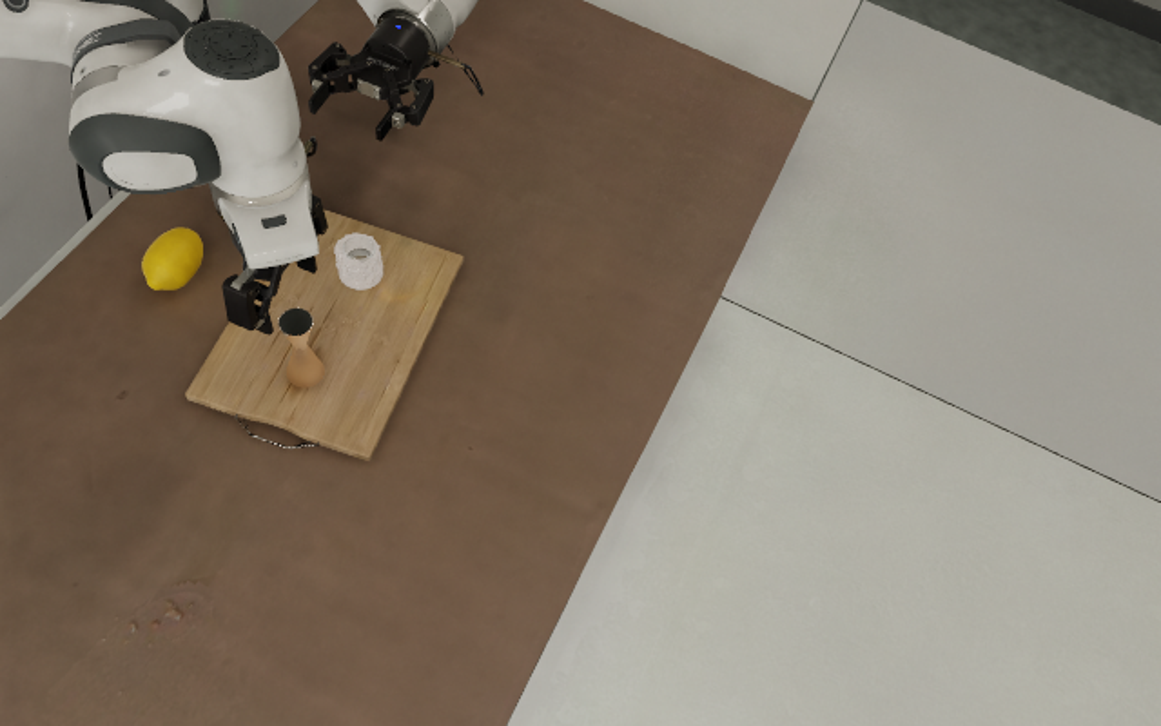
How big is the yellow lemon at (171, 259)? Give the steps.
Physical span ≈ 8.9 cm
Endpoints: (147, 284), (197, 235)
Span in pixels = √((197 - 147)² + (284 - 235)²) = 70 px
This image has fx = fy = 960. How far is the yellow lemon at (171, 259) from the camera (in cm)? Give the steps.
Distance = focal length · physical span / span in pixels = 960 · 8.9 / 70 = 122.1 cm
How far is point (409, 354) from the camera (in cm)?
124.4
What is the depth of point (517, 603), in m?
1.11
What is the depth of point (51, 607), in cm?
103.8
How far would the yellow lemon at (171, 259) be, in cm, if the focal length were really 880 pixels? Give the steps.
Distance = focal length · physical span / span in pixels = 880 · 8.9 / 70 = 111.9 cm
